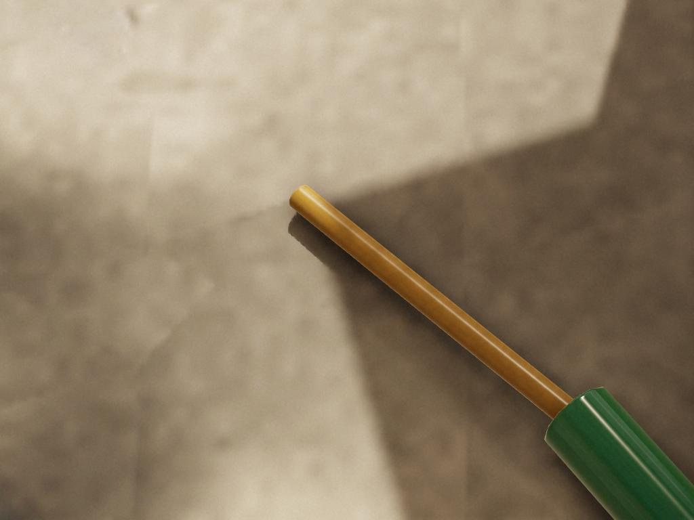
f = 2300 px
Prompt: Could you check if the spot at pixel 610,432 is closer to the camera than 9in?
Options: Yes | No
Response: No

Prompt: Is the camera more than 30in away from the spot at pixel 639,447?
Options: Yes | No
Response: No

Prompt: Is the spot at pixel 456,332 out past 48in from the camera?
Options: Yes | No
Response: No

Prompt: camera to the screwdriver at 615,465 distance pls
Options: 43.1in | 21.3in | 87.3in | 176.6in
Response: 21.3in

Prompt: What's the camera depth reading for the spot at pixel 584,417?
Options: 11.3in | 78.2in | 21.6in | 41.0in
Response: 21.6in

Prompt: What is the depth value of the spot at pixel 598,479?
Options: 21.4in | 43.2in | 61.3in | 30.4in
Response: 21.4in

